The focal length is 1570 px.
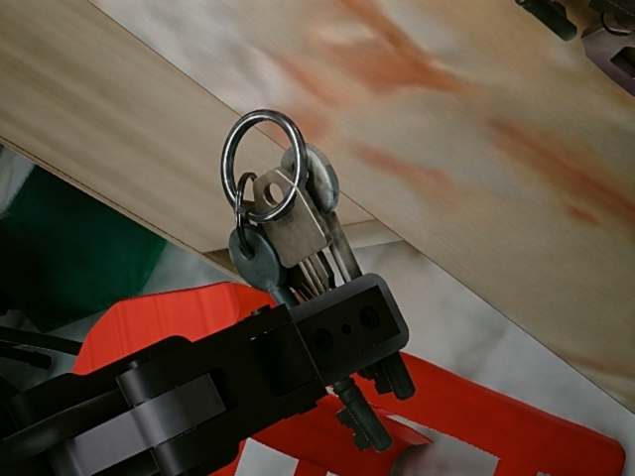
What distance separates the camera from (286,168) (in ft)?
1.409

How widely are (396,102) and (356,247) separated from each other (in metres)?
1.549

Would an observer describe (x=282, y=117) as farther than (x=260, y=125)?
No

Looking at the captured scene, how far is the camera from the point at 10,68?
1890 mm

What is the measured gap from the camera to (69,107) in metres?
1.938

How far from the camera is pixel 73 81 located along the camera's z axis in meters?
1.862

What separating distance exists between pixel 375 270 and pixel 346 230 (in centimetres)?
6.7

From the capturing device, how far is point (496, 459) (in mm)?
1697

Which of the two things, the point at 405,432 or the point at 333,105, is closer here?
the point at 333,105

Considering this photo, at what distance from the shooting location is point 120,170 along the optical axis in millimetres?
2076

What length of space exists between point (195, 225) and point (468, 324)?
488 mm

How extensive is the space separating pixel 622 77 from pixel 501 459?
1.011 m

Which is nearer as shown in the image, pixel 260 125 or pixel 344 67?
pixel 344 67

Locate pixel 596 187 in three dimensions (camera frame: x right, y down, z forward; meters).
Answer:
(0.103, -0.019, 0.580)

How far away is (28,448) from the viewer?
0.340 metres

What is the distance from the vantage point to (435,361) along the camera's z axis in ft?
6.133

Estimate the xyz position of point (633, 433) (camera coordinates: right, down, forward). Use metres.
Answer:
(0.313, 0.194, 1.555)
